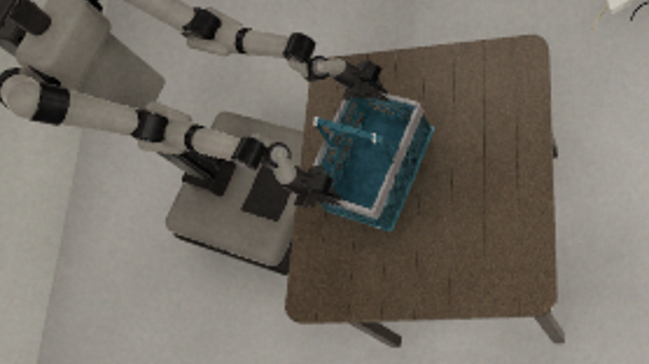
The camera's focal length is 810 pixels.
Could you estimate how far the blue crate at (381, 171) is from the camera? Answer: 2.08 m.
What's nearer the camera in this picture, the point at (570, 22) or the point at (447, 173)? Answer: The point at (447, 173).
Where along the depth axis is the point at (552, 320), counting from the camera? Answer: 2.19 m.
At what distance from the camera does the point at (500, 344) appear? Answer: 2.51 m.
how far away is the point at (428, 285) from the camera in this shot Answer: 1.97 m.
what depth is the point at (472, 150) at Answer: 2.05 m.
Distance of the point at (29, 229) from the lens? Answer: 3.41 m.
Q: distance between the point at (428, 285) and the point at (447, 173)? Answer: 0.29 m.
